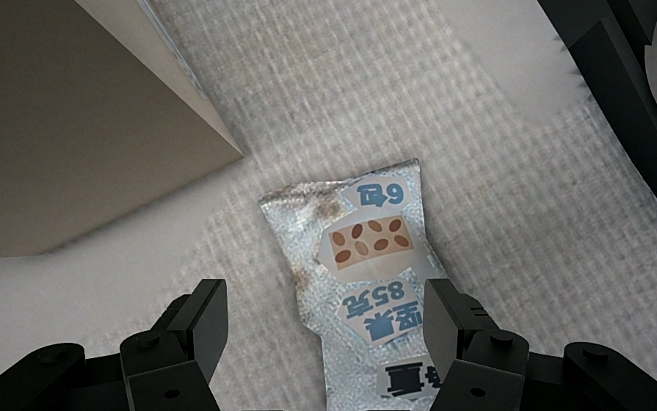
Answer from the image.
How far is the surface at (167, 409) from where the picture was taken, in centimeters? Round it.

around 8 centimeters

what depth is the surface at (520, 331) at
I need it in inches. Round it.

around 12 inches

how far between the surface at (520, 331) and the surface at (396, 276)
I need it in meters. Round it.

around 0.09 meters

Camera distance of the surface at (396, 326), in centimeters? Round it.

around 28 centimeters

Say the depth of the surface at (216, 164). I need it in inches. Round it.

around 12 inches

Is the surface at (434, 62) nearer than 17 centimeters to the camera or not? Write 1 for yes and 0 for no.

0

